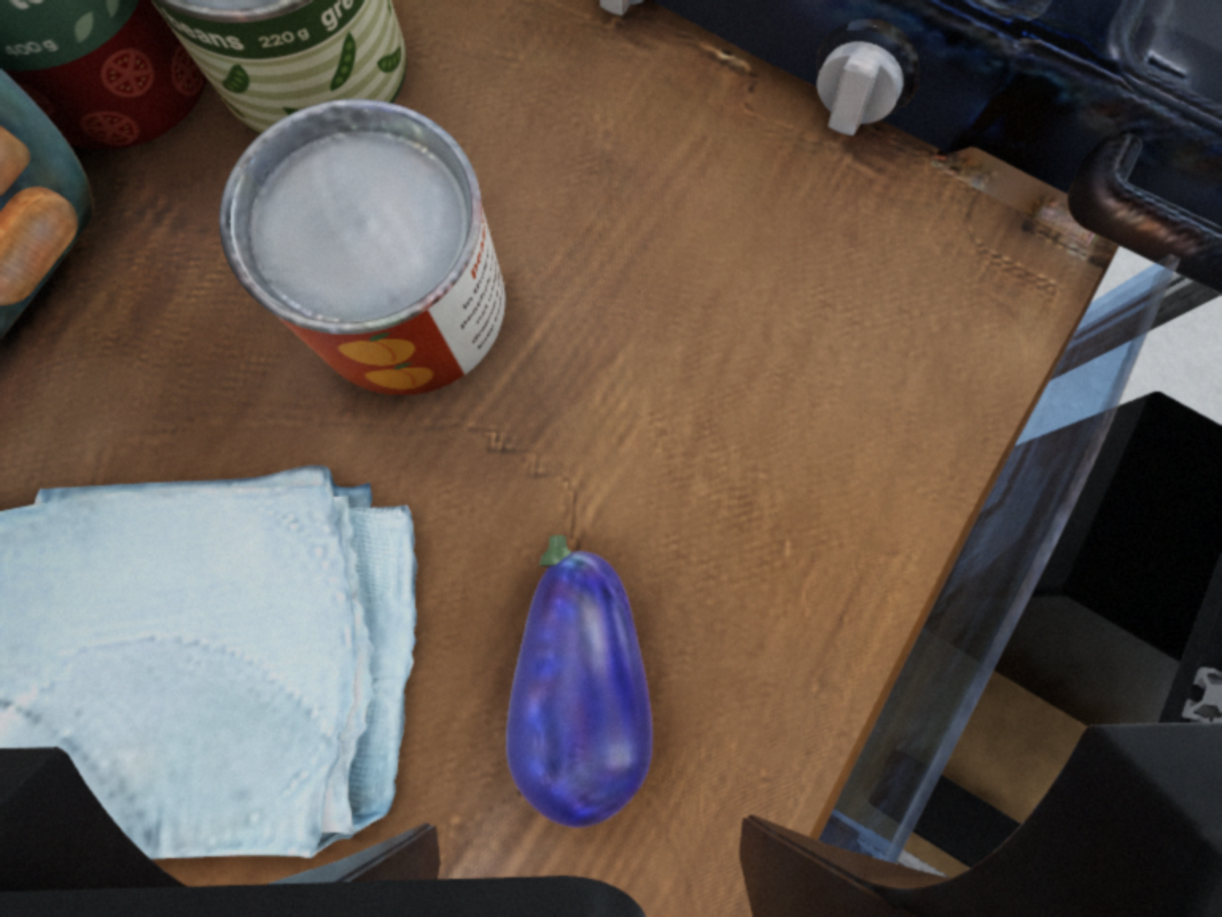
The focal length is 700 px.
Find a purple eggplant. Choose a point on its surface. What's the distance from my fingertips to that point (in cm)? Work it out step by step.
Where the fingertips would meet: pixel (590, 837), depth ≈ 14.7 cm
Purple eggplant: pixel (559, 675), depth ≈ 17.6 cm
Forward = object depth − fingertip depth = 17.6 − 14.7 = 2.9 cm
Right of the fingertips ≈ -0.9 cm
Down from the fingertips ≈ -2.5 cm
Total distance = √(forward² + right² + down²) = √(2.9² + (-0.9)² + (-2.5)²) = 3.9 cm
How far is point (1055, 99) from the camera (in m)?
0.218
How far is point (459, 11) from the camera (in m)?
0.260
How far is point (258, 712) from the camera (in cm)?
19.9
